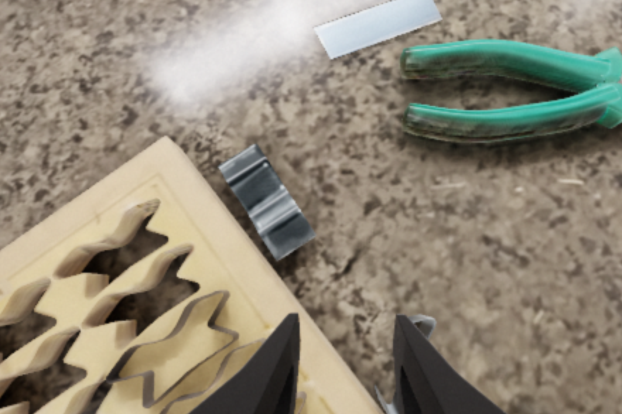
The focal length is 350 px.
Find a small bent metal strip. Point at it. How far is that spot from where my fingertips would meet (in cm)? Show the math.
Where the fingertips would meet: at (347, 329), depth ≈ 11.0 cm
Small bent metal strip: at (263, 211), depth ≈ 18.1 cm
Ahead = object depth - fingertip depth = 18.1 - 11.0 = 7.1 cm
Right of the fingertips ≈ -4.2 cm
Down from the fingertips ≈ -3.9 cm
Total distance = √(ahead² + right² + down²) = √(7.1² + (-4.2)² + (-3.9)²) = 9.1 cm
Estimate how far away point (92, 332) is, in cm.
16.1
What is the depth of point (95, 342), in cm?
16.1
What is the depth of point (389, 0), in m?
0.215
